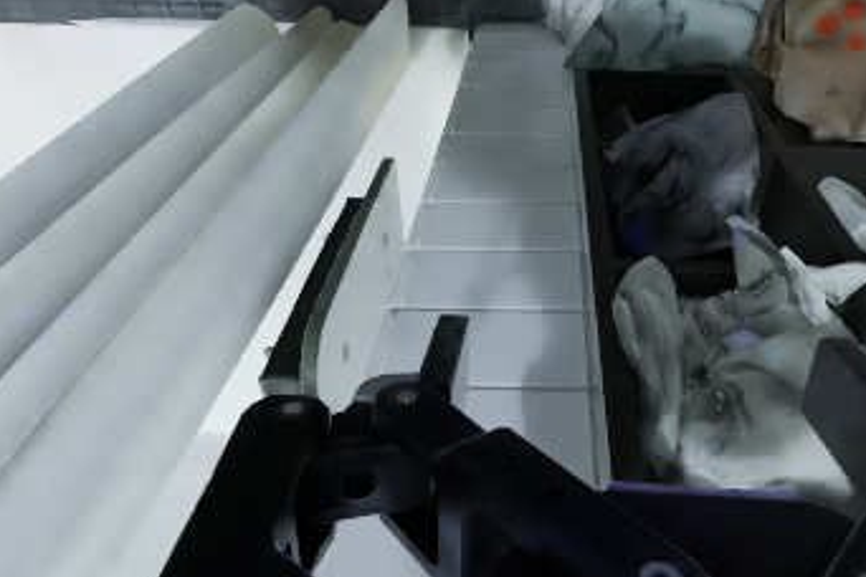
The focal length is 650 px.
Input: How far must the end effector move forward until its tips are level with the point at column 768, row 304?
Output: 0.287m from the fingertips.
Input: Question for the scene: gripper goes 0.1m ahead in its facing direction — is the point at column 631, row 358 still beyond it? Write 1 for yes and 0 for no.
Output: 1
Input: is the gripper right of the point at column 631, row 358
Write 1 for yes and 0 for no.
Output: 0
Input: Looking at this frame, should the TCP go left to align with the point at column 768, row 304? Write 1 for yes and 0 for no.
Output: 0
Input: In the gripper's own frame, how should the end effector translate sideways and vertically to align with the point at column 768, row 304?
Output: Move 0.149m to the right and 0.109m down.
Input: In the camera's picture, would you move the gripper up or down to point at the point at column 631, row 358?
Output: Shift down.
